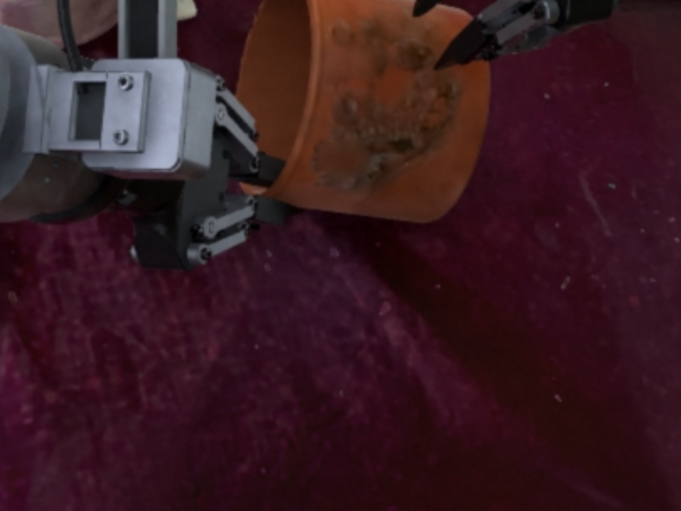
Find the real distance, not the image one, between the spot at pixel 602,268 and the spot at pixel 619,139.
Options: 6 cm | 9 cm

9 cm

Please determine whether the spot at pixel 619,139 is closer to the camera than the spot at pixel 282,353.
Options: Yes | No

No

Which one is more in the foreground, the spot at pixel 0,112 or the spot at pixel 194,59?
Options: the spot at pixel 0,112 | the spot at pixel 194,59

the spot at pixel 0,112

